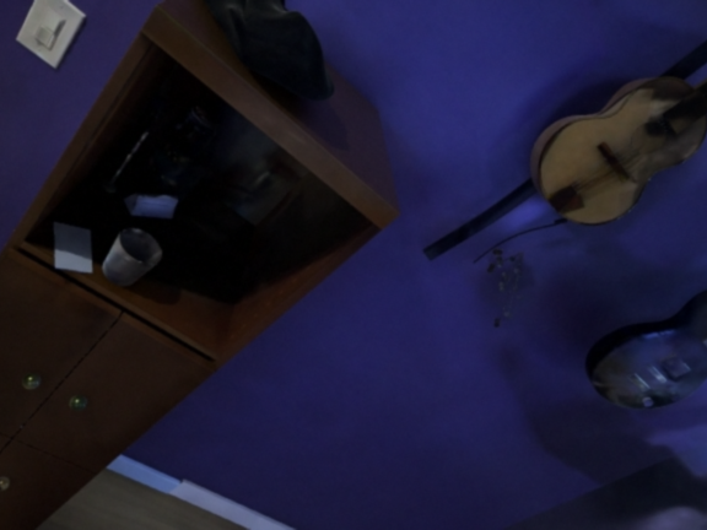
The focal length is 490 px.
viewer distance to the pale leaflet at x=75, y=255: 682 mm
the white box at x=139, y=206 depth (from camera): 828 mm
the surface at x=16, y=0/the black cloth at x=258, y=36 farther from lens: the surface at x=16, y=0
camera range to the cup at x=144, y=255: 735 mm
